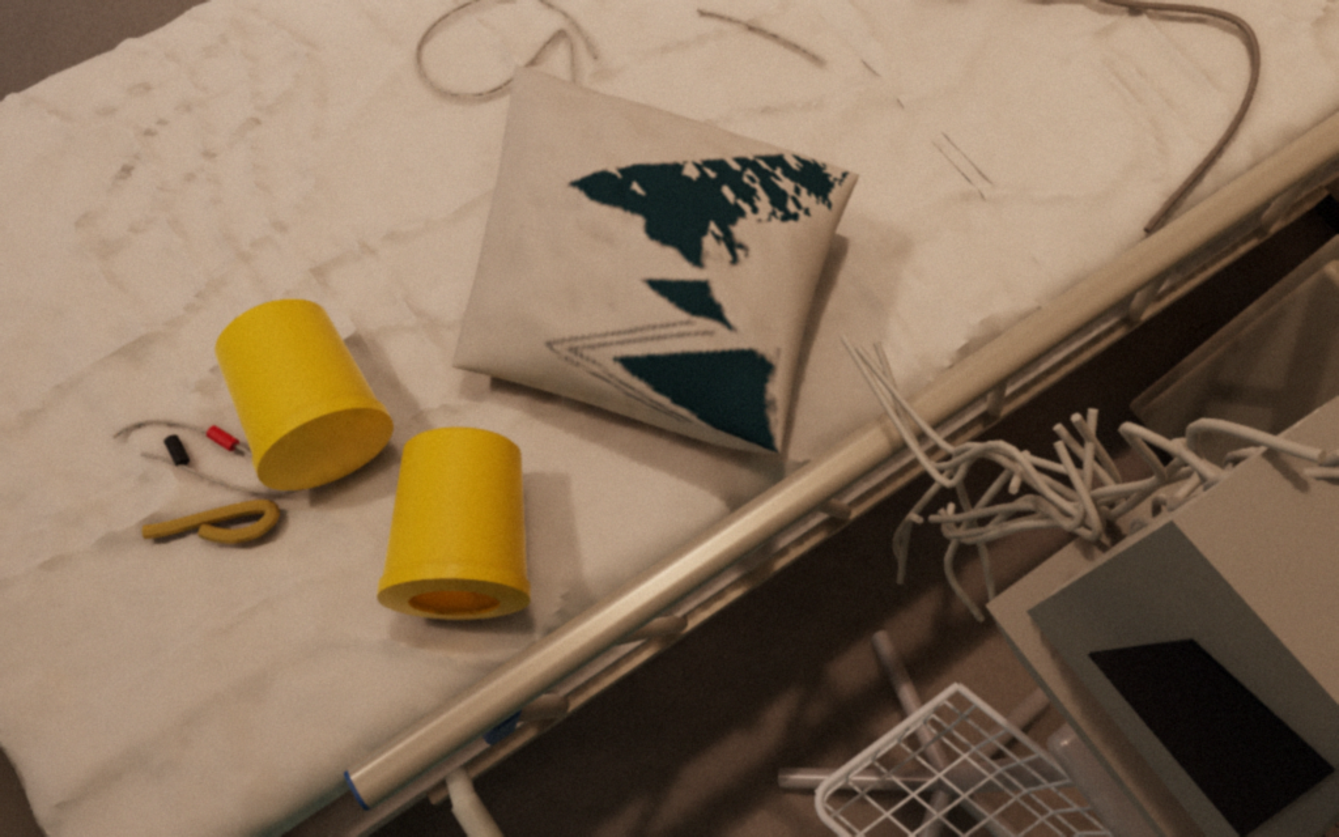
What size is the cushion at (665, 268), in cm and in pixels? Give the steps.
Physical size ≈ 32.6 cm
Edges: (487, 216), (809, 311)
Size in the image = √((809 - 487)² + (311 - 216)²) = 336 px
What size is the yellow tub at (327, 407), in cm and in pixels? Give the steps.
Physical size ≈ 17.7 cm
Edges: (254, 307), (339, 477)
Size in the image = √((339 - 254)² + (477 - 307)²) = 190 px
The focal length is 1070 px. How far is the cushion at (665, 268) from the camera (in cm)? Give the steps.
Distance = focal length · physical size / size in the image = 1070 · 32.6 / 336 = 103.8 cm
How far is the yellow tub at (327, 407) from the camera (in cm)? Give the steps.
Distance = focal length · physical size / size in the image = 1070 · 17.7 / 190 = 99.7 cm
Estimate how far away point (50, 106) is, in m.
1.179
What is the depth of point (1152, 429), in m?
1.702
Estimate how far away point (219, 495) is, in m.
1.034
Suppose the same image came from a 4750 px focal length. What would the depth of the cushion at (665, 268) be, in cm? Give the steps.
Distance = focal length · physical size / size in the image = 4750 · 32.6 / 336 = 460.9 cm
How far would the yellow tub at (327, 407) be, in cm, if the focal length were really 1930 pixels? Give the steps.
Distance = focal length · physical size / size in the image = 1930 · 17.7 / 190 = 179.8 cm
